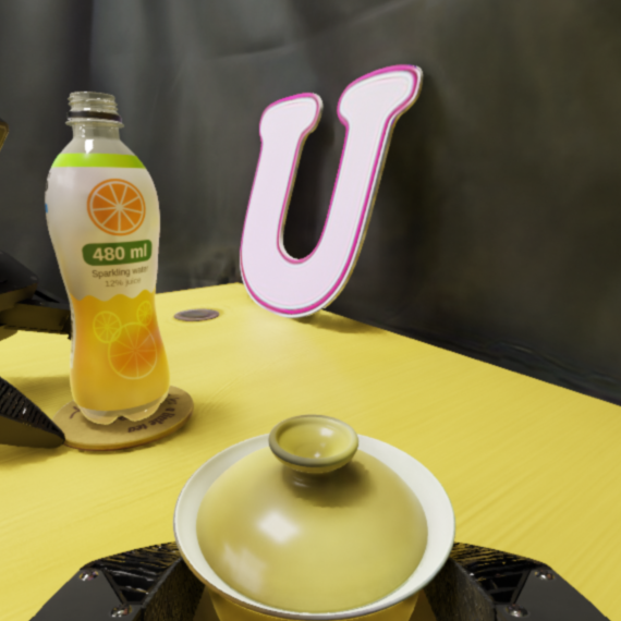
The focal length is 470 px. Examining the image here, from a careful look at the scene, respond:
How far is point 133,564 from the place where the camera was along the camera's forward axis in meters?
0.136

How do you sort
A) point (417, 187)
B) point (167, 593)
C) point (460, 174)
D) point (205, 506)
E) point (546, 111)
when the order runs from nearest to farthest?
point (167, 593), point (205, 506), point (546, 111), point (460, 174), point (417, 187)

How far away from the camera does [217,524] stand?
0.146 metres

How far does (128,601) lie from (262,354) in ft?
1.160

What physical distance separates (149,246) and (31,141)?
68.5cm

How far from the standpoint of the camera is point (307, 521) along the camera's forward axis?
13.9cm

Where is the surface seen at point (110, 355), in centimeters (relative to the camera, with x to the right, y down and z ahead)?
(-12.6, 2.9, 29.6)

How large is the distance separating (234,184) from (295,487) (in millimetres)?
678

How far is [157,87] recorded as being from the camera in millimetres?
787

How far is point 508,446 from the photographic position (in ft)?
1.007

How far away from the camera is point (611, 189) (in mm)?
376

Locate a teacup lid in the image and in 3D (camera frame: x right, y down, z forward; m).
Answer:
[333, 520], at (0.007, 0.062, 0.140)

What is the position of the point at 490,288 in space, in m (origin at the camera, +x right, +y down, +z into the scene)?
(0.202, -0.025, 0.533)

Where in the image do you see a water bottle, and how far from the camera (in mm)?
[108, 264], 281 mm

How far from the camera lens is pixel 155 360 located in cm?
31.5

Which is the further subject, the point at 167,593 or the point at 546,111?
the point at 546,111

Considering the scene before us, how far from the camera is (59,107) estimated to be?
2.675 ft

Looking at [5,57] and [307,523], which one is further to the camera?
[5,57]

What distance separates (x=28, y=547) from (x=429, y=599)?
181mm
